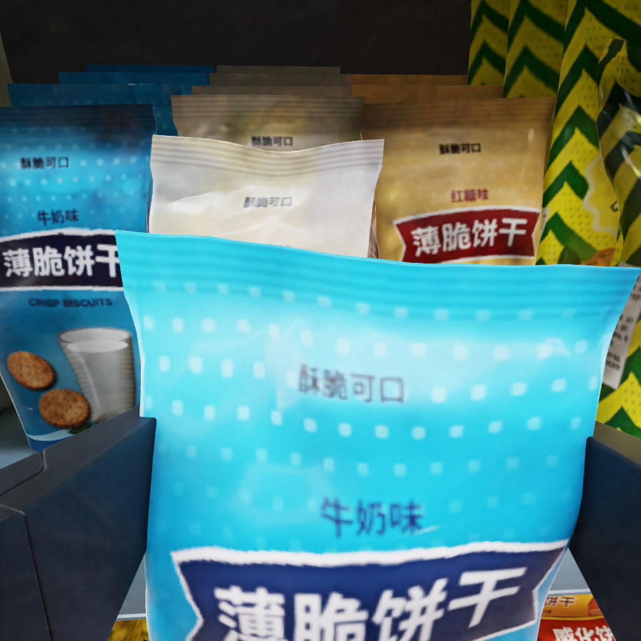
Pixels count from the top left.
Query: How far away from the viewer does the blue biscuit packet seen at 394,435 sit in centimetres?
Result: About 8.6 cm
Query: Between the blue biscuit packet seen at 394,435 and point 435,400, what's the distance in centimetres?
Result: About 0.9 cm
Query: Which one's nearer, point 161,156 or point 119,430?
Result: Point 119,430
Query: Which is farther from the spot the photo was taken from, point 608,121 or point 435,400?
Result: Point 608,121
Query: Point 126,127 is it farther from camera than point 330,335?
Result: Yes
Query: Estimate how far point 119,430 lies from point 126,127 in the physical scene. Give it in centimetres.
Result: About 17.7 cm
